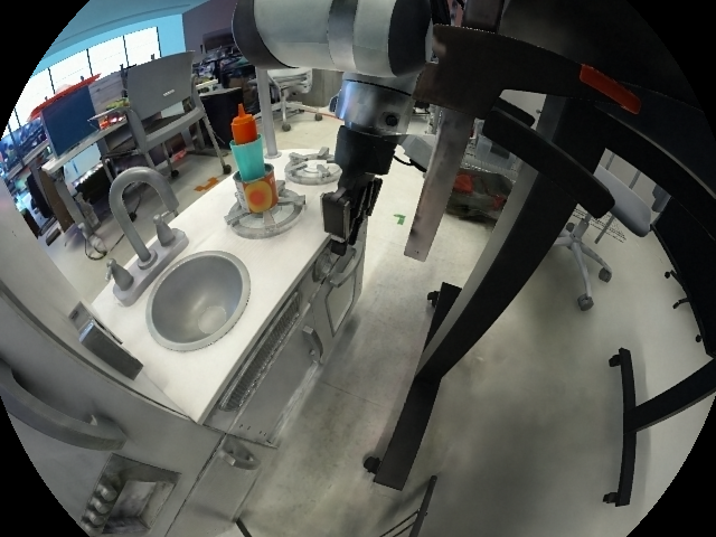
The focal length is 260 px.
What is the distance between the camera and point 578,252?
889mm

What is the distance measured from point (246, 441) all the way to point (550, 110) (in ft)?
1.89

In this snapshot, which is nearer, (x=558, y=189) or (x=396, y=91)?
(x=558, y=189)

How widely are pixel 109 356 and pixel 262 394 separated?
0.811ft

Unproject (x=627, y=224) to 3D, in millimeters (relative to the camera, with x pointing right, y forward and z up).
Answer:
(917, 543, 151)

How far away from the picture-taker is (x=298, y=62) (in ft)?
0.56

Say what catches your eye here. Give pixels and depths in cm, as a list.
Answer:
- faucet handle (166,234): 32.8 cm
- toy cabinet door (225,487): 28.1 cm
- orange-red squeeze bottle (246,130): 29.6 cm
- sink bowl (186,301): 34.5 cm

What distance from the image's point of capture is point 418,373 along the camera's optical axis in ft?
1.83

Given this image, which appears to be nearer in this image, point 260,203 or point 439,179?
point 439,179

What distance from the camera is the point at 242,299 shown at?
30.0cm

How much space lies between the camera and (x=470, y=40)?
0.261ft

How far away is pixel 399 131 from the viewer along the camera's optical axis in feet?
0.85

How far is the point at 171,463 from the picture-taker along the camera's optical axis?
166 millimetres

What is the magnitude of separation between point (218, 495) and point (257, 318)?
322mm

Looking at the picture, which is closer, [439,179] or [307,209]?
[439,179]

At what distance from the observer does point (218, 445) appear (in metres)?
0.25

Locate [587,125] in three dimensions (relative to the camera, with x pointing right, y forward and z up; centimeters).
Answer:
(19.6, 13.7, 12.1)

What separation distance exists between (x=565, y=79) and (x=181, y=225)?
0.53 m
